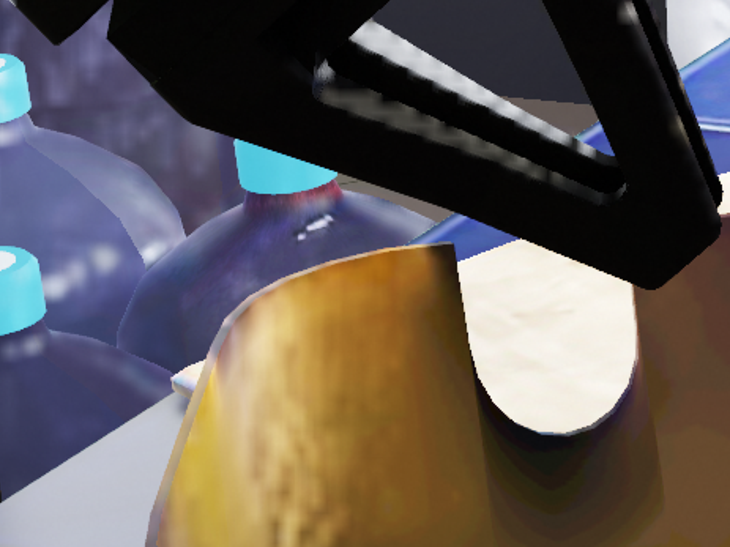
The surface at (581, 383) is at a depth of 79.5 cm.
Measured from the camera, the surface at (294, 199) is 200.3 cm away.
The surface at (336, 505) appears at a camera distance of 64.4 cm.
